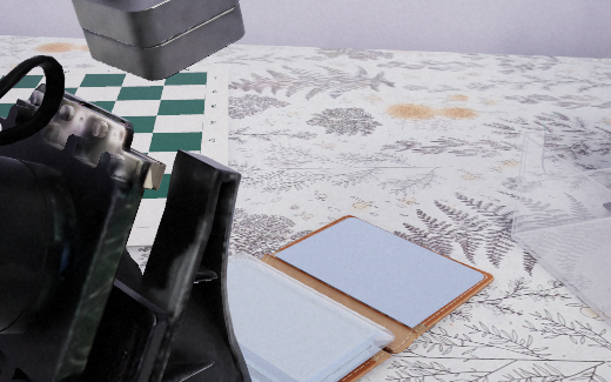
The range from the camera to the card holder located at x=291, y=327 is 35.0 cm.
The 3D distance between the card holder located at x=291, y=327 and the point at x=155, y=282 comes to 11.0 cm.
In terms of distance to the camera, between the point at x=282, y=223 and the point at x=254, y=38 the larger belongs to the point at x=254, y=38.
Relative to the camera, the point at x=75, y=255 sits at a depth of 24.3 cm.
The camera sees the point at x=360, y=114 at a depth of 63.6 cm.
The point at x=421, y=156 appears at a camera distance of 56.1 cm.
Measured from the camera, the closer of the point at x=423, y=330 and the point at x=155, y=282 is the point at x=155, y=282.
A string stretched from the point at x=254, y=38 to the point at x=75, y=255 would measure 61.4 cm.
